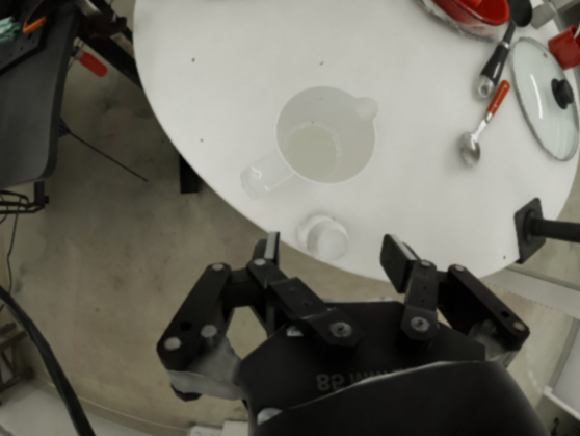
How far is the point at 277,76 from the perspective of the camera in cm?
27.5

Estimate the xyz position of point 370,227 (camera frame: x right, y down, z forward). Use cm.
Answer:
(9.1, 1.1, 29.2)

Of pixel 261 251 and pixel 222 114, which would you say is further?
pixel 222 114

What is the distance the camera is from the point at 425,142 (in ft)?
0.950

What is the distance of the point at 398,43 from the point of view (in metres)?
0.279

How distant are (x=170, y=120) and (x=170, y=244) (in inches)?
32.65

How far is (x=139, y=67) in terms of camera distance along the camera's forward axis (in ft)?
0.862

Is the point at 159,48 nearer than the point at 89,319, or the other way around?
the point at 159,48

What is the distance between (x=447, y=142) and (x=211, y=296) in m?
0.327

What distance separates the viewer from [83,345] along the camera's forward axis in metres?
0.998

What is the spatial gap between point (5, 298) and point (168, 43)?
32.7 centimetres

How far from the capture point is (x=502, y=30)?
0.939ft

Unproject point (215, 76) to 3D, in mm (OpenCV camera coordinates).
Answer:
(-85, -163, 270)

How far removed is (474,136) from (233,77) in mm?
318

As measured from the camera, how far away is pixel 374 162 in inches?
11.32

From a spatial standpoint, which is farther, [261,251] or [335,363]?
[261,251]

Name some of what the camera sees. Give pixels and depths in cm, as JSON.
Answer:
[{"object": "glass pot lid", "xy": [551, 85], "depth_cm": 26.6}, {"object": "translucent measuring cup", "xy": [314, 137], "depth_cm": 28.1}, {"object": "white shaker", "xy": [325, 235], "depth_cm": 21.9}, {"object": "black serving spoon", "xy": [520, 19], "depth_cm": 27.5}, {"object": "metal spoon", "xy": [472, 143], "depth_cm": 29.2}, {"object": "chair", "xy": [11, 341], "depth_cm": 78.2}]

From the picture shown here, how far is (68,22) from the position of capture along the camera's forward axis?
16.9 cm
